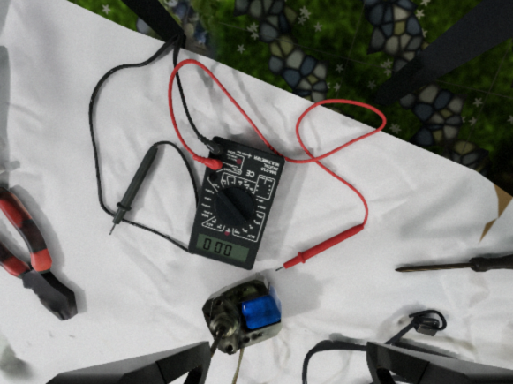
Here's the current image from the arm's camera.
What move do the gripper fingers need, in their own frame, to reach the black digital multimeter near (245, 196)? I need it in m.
It needs 0.039 m to the left, 0.101 m up and 0.079 m forward.
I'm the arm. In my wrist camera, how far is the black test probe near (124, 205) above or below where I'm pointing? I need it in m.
0.094 m up.
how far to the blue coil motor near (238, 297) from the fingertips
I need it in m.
roughly 0.112 m
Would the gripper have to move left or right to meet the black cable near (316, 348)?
Right for the black cable near (316, 348).
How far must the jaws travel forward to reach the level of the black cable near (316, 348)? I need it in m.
The black cable near (316, 348): 0.125 m.
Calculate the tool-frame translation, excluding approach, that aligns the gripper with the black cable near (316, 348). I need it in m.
The in-plane displacement from the gripper axis to the black cable near (316, 348) amounts to 0.035 m to the right and 0.067 m down.
